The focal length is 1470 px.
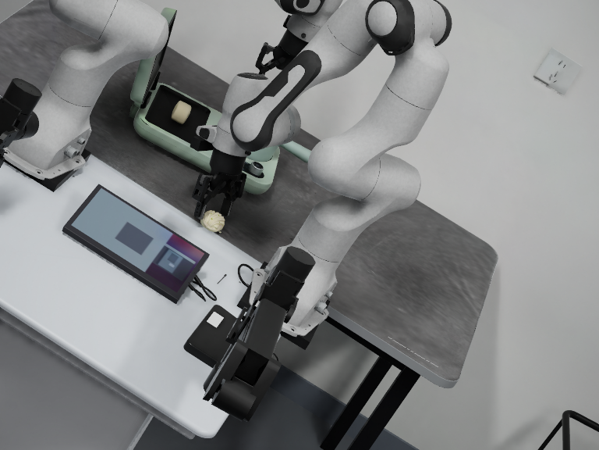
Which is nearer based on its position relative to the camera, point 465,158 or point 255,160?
point 255,160

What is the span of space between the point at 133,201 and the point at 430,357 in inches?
29.56

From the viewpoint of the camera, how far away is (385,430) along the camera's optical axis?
4.276 meters

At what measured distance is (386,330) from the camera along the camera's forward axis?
3321 mm

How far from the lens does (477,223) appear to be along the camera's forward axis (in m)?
3.979

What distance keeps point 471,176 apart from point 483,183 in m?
0.036

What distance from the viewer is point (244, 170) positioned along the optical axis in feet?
11.421

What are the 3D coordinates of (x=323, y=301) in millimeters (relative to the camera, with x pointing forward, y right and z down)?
(3154, 51, 165)

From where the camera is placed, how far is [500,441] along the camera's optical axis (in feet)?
13.806

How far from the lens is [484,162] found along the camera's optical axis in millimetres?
3909

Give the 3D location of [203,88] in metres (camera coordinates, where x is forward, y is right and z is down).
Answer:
(3.884, -0.254, -0.359)

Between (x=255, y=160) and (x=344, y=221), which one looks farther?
(x=255, y=160)

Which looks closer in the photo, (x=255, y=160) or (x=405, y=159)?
(x=255, y=160)

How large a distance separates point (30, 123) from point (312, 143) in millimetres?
1275

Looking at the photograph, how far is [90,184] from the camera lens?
3176 mm

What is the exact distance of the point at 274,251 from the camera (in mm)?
3362

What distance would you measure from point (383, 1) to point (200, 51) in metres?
1.190
